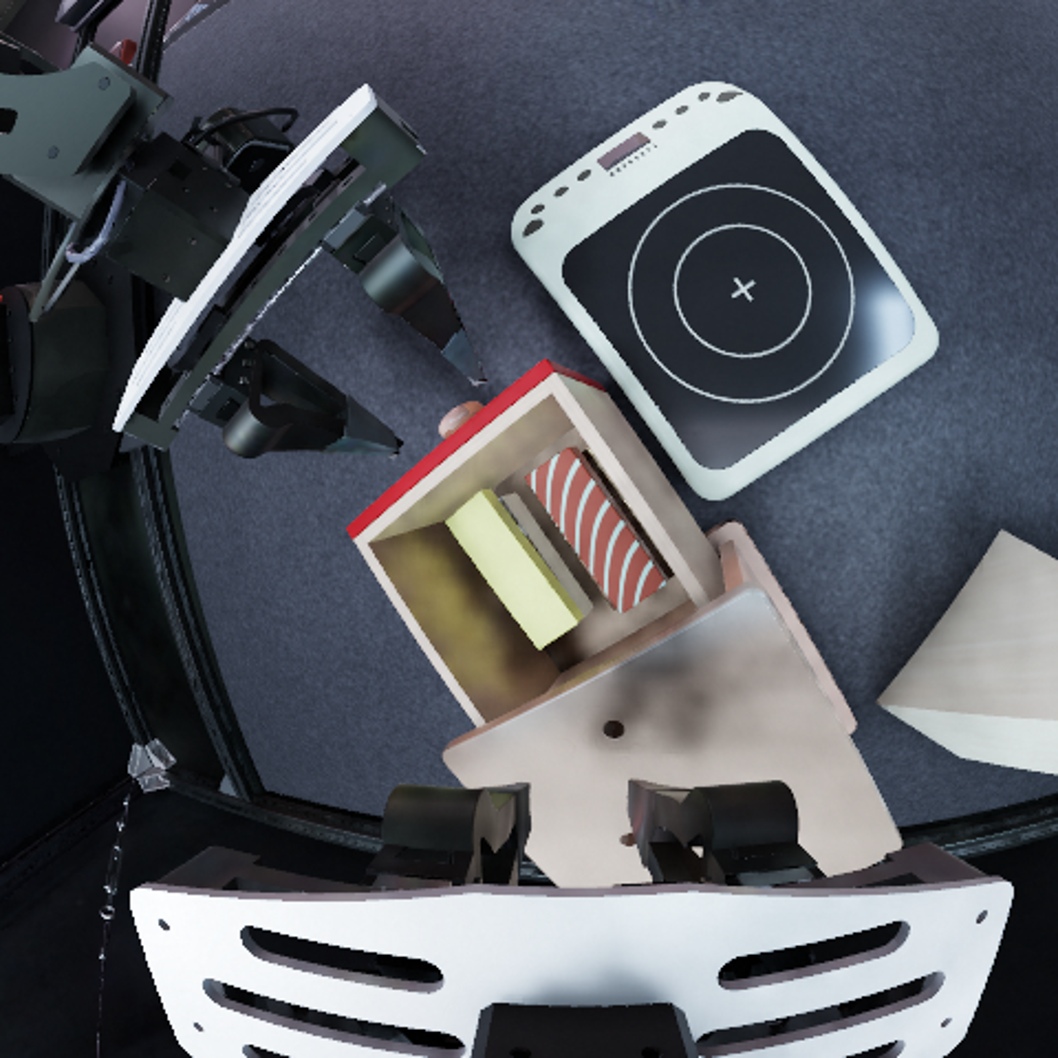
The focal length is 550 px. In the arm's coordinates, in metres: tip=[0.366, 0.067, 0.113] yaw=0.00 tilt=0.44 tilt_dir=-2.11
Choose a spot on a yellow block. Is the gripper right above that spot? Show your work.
Yellow block: at (503, 558)
Spot straight below the gripper: (593, 750)
Gap right in the image ≈ -0.057 m
Gap up in the image ≈ 0.053 m
Image right, in the arm's axes = (cos(yaw), sin(yaw)) = (cos(0.00), sin(0.00)) = (1.000, 0.000)
Image up, in the arm's axes = (-sin(yaw), cos(yaw)) = (0.000, 1.000)
Move = gap right × image right + gap up × image up = -0.057 × (1.000, 0.000) + 0.053 × (0.000, 1.000) = (-0.057, 0.053) m
New position = tip + move = (0.366, 0.067) + (-0.057, 0.053) = (0.309, 0.120) m
Length of the move = √((-0.057)² + 0.053²) = 0.078 m
Lined up (within 0.02 m)? 0.078 ≥ 0.02, so no
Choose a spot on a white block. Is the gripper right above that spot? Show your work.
White block: at (525, 519)
Spot straight below the gripper: (593, 750)
Gap right in the image ≈ -0.053 m
Gap up in the image ≈ 0.068 m
Image right, in the arm's axes = (cos(yaw), sin(yaw)) = (cos(0.00), sin(0.00)) = (1.000, 0.000)
Image up, in the arm's axes = (-sin(yaw), cos(yaw)) = (0.000, 1.000)
Move = gap right × image right + gap up × image up = -0.053 × (1.000, 0.000) + 0.068 × (0.000, 1.000) = (-0.053, 0.068) m
New position = tip + move = (0.366, 0.067) + (-0.053, 0.068) = (0.313, 0.135) m
Length of the move = √((-0.053)² + 0.068²) = 0.086 m
Lined up (within 0.02 m)? 0.086 ≥ 0.02, so no
